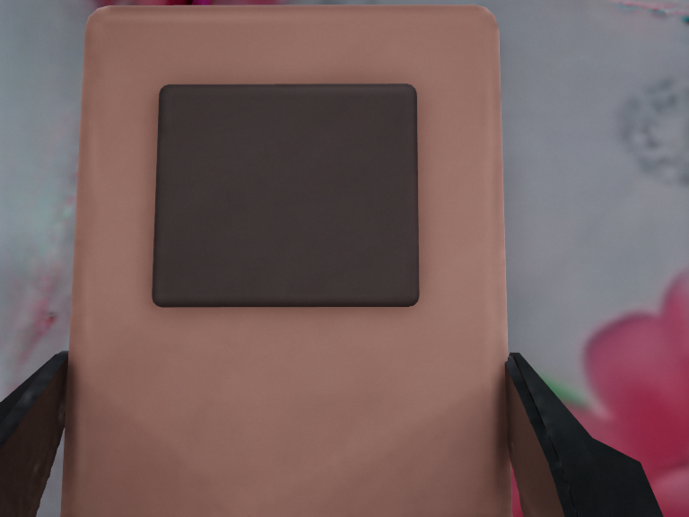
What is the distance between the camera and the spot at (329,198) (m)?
Approximately 0.135 metres.
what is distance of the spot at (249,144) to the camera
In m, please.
Close to 0.137 metres.
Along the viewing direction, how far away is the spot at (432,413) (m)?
Roughly 0.132 metres.
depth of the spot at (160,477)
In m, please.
Close to 0.131 metres.
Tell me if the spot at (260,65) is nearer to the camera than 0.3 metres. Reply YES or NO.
YES
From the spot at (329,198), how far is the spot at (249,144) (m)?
Close to 0.017 metres.
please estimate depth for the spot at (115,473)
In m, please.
About 0.131 metres.
